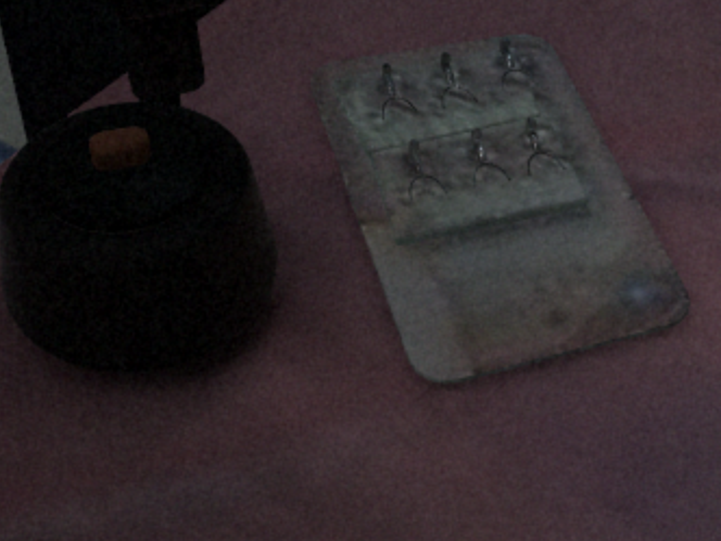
1. Along the viewing direction, how far away is point column 572, row 326? Answer in a sentence.
I'd say 0.639m.
2. From the camera, how far is the black lid at column 94, row 179? Tell me briefly.
Approximately 0.617m.
3. how far away is point column 494, row 81 from the black container at column 116, row 285
Tell me briefly.
About 0.203m apart.
4. How far is the black container at column 116, row 285 from me, looking through this camera? Tell me briefly.
0.603m.
5. Depth check: is point column 3, row 292 in front of point column 335, row 74 from the camera's point of view? (Y/N)
Y
6. Tell me the distance from the viewpoint to point column 494, row 81. Tell me briefly.
Around 0.731m.
7. For the log: distance between the black lid at column 94, row 179 and point column 3, row 292? Tell me briefly.
About 0.061m.
